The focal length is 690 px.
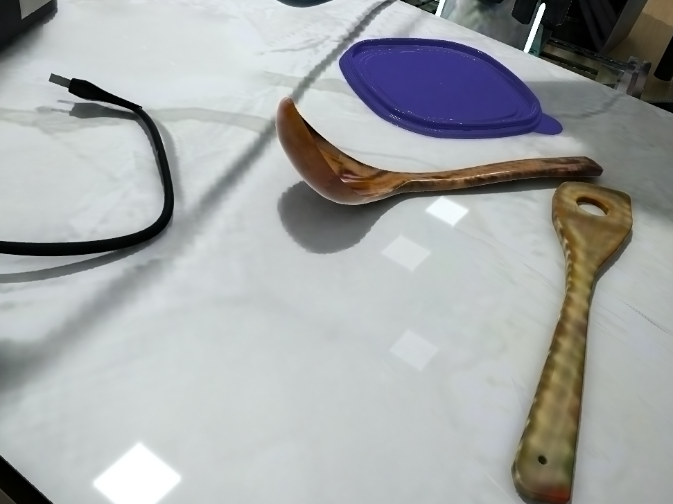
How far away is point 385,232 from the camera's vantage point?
1.473 ft

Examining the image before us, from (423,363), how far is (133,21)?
44.0cm

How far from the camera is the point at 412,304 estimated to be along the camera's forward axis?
40.1cm

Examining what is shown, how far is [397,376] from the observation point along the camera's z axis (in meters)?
0.357

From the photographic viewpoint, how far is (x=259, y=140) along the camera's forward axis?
50.8 cm

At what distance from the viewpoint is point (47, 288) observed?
362 millimetres

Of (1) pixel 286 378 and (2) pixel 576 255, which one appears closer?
(1) pixel 286 378

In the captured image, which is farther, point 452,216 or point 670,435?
point 452,216

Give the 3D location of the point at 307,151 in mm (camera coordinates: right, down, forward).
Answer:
(-17, -59, 406)

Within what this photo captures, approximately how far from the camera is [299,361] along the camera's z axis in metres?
0.354

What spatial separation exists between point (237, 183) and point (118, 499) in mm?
234

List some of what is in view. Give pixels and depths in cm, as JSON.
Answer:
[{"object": "black power cord", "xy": [91, 88], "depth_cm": 48.6}, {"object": "light wooden utensil", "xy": [596, 244], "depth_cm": 46.6}, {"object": "wooden spoon", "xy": [362, 178], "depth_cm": 48.1}, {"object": "purple lid", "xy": [489, 109], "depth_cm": 60.3}]

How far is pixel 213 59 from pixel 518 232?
30.2 centimetres

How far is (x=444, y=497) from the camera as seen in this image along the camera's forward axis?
30.8 centimetres

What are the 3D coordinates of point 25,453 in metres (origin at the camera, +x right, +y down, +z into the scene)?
(-0.130, 0.085, 0.290)

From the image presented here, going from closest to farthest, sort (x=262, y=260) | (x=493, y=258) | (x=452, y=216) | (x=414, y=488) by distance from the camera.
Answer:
(x=414, y=488), (x=262, y=260), (x=493, y=258), (x=452, y=216)

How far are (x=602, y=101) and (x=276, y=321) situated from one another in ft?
1.492

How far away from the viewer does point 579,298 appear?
0.420 meters
